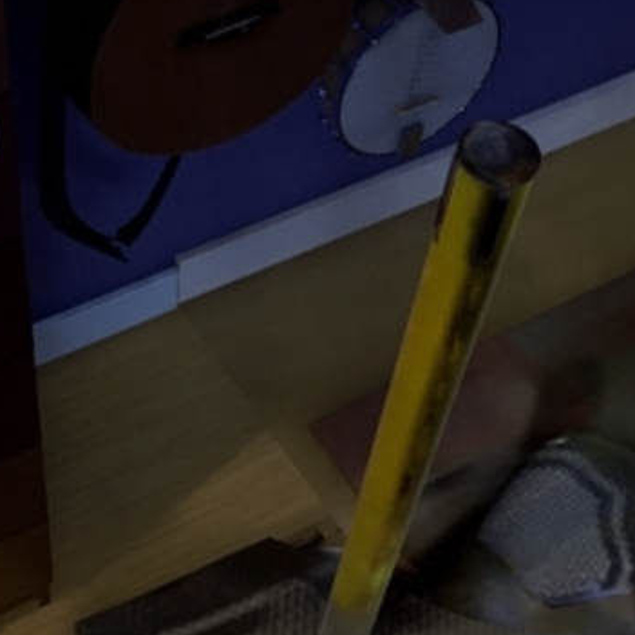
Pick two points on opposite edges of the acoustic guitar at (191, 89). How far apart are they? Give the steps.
Physical size ~ 34.1 cm
Endpoints: (39, 89), (307, 89)
Size in pixels = 307 - 39 = 268 px
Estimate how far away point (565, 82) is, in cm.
246.0
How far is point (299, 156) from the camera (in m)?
2.176
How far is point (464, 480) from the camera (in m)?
2.152
